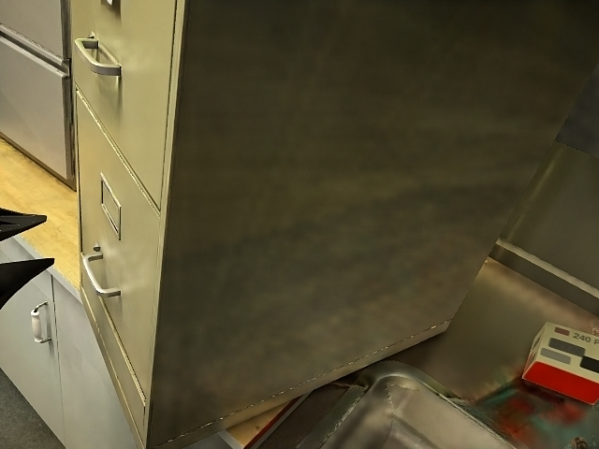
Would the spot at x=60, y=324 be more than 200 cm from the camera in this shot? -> No
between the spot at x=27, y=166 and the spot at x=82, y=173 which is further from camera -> The spot at x=27, y=166
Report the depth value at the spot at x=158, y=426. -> Approximately 64.0 cm
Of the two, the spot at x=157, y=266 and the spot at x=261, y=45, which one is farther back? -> The spot at x=157, y=266
